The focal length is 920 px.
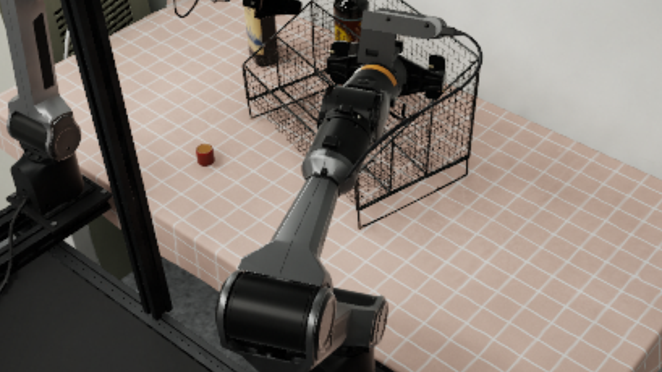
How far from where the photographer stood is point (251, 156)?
5.125 ft

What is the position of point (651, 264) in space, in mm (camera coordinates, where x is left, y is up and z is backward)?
(-479, -118, -1336)

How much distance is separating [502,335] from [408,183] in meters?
0.302

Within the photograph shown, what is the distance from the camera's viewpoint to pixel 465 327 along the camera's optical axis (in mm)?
1263

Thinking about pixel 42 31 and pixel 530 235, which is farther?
pixel 530 235

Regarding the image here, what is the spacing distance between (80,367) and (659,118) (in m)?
0.939

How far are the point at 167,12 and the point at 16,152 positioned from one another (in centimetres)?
43.5

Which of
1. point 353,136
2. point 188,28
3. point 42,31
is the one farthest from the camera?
point 188,28

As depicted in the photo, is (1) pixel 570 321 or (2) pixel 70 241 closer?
(1) pixel 570 321

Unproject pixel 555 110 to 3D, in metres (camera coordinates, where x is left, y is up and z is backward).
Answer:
(-0.387, 0.130, -1.553)

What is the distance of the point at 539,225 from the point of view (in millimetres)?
1407

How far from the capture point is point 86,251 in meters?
1.951

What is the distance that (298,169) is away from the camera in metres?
1.532

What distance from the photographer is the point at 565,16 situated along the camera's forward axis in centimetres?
143.6

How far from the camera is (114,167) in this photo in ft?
3.771

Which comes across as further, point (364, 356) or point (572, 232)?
point (572, 232)

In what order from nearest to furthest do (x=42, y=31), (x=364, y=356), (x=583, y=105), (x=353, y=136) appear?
(x=353, y=136), (x=364, y=356), (x=42, y=31), (x=583, y=105)

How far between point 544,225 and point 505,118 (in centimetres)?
27.5

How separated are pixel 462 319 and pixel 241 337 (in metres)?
0.522

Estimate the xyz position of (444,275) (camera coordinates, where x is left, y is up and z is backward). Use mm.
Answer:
(-167, -132, -1338)

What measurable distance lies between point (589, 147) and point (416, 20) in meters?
0.627

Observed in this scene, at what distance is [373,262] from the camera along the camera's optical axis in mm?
1364

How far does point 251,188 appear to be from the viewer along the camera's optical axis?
150.0 centimetres
